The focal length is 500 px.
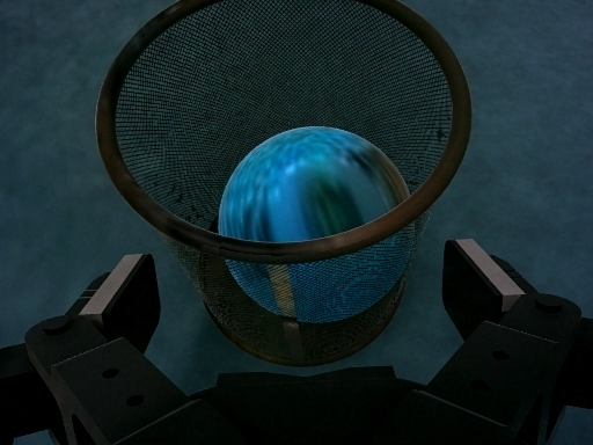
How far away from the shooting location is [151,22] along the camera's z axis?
13.1 centimetres

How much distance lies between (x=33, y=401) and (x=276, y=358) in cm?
9.5

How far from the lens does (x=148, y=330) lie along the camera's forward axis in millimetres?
138

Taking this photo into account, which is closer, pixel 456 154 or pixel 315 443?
pixel 315 443

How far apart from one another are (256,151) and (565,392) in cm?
10.8

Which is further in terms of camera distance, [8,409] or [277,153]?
[277,153]

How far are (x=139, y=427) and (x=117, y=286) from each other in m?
0.06

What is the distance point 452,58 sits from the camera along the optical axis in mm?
122

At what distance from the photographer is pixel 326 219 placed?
14.2cm

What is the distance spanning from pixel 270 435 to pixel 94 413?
2.5 centimetres

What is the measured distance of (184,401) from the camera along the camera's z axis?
7.1 centimetres

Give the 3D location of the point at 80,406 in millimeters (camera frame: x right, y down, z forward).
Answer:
(-32, 27, 73)

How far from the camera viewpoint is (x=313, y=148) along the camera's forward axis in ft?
0.49

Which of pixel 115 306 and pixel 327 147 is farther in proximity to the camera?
pixel 327 147

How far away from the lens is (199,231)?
101 mm

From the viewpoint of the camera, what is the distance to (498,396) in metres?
0.07

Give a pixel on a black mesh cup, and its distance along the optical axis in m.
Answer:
(211,247), 0.099 m

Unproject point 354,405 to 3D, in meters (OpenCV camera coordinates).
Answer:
(0.009, 0.029, 0.078)
